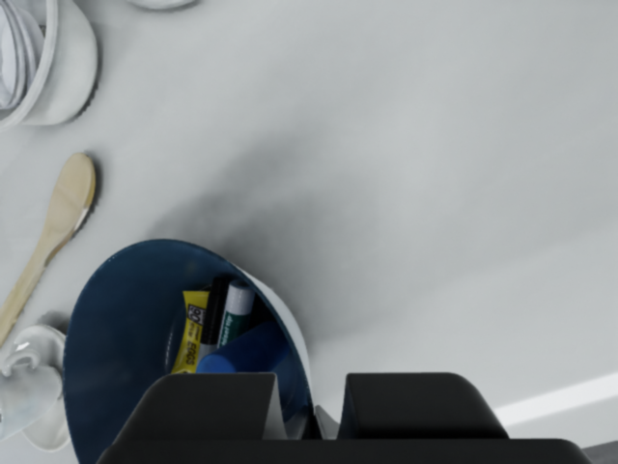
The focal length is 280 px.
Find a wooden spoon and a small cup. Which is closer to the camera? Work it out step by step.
Wooden spoon: pixel (58, 231), depth ≈ 28.4 cm
Small cup: pixel (21, 402), depth ≈ 24.2 cm
Depths: 24.2 < 28.4
Closer: small cup
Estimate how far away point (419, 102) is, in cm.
16.8
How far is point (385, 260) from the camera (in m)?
0.175
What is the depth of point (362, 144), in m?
0.180
